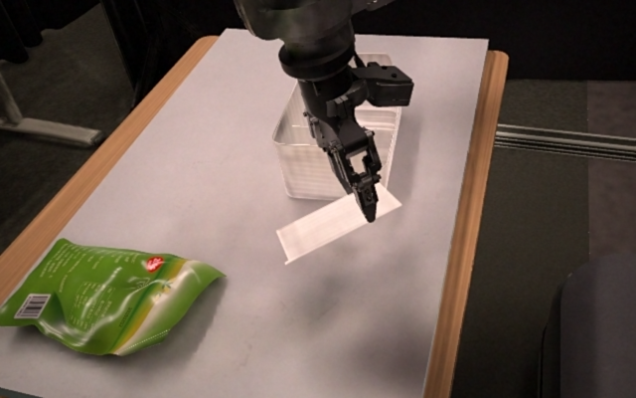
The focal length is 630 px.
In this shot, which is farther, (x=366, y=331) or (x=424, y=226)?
(x=424, y=226)

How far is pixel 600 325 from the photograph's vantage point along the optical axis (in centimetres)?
106.8

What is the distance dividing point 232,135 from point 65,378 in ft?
1.42

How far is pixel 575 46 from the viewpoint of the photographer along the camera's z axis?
2.06m

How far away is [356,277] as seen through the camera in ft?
2.33

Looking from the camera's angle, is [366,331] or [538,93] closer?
[366,331]

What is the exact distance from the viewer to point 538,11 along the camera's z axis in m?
2.02

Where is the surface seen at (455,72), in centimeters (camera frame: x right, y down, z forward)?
(22.3, -20.6, 101.9)

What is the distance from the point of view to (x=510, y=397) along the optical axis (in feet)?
4.21

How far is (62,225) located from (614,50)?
1837mm

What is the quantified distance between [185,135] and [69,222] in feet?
0.72

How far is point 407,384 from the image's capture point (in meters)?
0.60

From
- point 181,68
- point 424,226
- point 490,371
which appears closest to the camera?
point 424,226

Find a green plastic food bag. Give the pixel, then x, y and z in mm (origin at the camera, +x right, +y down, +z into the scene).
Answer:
(143, 287), at (-192, 97, 691)

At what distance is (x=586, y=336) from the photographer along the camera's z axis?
1.06 meters

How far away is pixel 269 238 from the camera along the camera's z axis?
771mm

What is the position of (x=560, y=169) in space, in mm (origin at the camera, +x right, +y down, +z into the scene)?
(696, -84, 1797)

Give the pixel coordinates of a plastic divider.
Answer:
(304, 230)

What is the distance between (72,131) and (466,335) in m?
1.49
